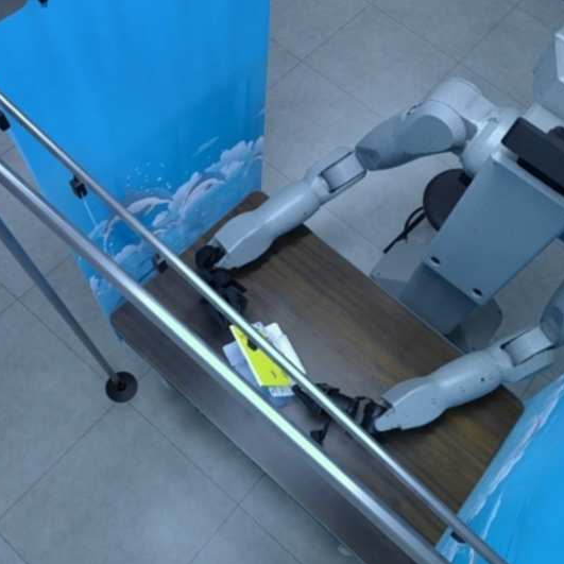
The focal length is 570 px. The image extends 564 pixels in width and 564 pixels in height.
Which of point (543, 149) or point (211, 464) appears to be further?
point (211, 464)

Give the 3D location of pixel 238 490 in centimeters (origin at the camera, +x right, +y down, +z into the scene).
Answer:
(-15.9, 76.4, 209.6)

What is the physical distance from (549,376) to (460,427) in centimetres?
107.5

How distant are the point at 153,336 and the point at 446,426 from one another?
32.19 inches

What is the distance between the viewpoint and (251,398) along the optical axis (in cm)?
52.8

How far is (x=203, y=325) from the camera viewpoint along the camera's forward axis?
156.7 cm

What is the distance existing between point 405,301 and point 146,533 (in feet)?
4.030

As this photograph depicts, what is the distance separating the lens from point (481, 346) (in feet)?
6.583

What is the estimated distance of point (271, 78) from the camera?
290.6 cm

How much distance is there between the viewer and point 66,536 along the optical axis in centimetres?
199.5

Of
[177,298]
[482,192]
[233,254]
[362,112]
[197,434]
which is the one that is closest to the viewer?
[482,192]

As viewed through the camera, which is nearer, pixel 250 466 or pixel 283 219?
pixel 283 219

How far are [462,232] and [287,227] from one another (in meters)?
0.480

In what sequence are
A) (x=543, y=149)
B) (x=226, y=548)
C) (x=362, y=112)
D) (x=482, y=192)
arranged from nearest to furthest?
(x=543, y=149)
(x=482, y=192)
(x=226, y=548)
(x=362, y=112)

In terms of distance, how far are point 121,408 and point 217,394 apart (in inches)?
33.21

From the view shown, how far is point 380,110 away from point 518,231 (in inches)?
76.94

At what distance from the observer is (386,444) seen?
1471 mm

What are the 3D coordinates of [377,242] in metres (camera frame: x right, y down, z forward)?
(0.430, -0.177, 2.563)

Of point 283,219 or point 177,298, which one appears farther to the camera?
point 177,298

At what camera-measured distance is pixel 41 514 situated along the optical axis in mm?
2019

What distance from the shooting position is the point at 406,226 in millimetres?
2386

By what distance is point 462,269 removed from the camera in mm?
1280

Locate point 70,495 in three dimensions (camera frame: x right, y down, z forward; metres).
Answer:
(-0.753, 0.761, 2.050)
